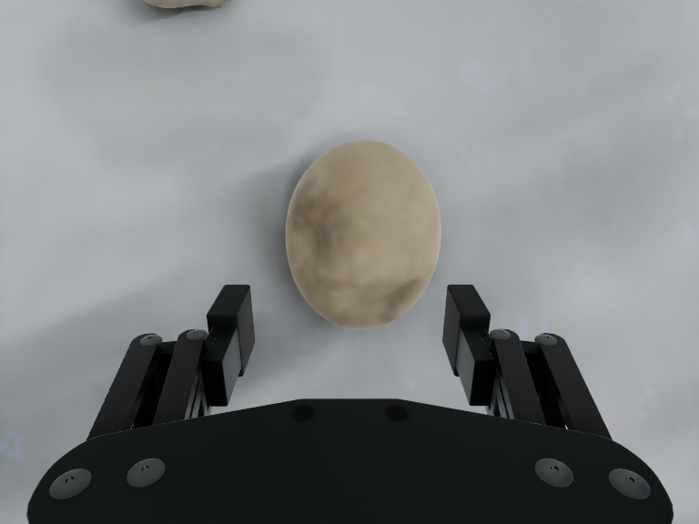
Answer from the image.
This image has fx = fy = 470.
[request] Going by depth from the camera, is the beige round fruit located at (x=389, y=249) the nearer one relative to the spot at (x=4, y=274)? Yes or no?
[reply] Yes
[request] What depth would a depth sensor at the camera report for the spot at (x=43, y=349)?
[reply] 17.4 centimeters
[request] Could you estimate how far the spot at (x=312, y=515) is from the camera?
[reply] 6.3 centimeters
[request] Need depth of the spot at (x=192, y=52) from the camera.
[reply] 18.9 centimeters
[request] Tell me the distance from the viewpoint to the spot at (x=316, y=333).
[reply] 19.1 centimeters
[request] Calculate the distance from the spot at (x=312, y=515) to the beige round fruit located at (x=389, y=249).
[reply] 8.7 centimeters
